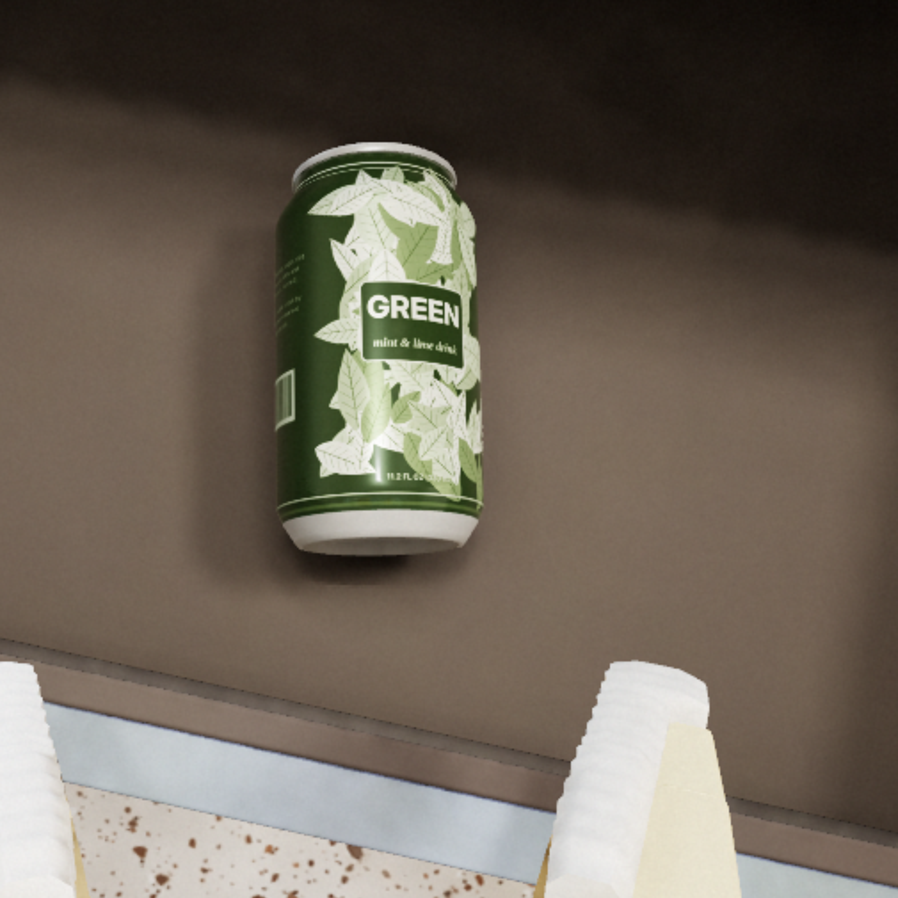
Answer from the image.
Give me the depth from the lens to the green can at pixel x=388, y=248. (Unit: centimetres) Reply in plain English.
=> Maybe 31.6 cm.
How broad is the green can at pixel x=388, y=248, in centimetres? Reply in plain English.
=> 6.3 cm, roughly.
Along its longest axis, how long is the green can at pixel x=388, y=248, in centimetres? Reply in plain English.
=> I'd say 13.1 cm.
